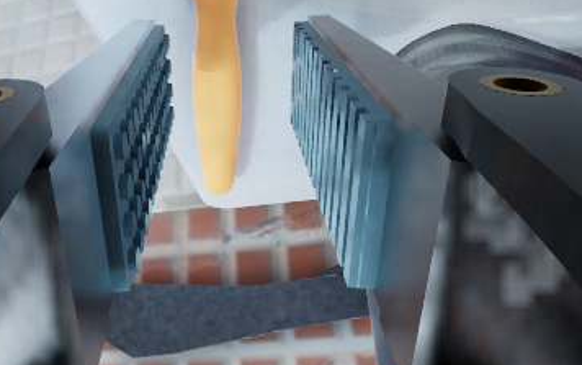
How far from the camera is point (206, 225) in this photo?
223mm

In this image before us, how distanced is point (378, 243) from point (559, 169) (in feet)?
0.105

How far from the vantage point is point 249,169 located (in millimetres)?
188

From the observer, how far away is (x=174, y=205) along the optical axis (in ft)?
0.748

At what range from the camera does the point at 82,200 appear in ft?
0.157

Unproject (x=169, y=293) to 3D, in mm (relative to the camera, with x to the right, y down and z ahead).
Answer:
(-51, 46, 208)

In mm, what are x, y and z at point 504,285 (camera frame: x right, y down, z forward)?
(18, 9, 48)

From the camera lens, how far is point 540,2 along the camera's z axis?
13.1 cm

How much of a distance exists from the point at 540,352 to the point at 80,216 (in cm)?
4.5

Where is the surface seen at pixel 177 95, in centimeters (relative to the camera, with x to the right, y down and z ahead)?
(-3.4, -2.5, 14.6)

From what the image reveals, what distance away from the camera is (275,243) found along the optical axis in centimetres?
21.5

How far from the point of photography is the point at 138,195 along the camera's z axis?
6.3 cm

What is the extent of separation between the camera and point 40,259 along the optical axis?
0.135 feet

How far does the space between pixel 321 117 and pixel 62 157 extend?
45 millimetres

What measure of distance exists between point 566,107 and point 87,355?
4.7 cm

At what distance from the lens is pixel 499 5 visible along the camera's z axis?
0.130 metres
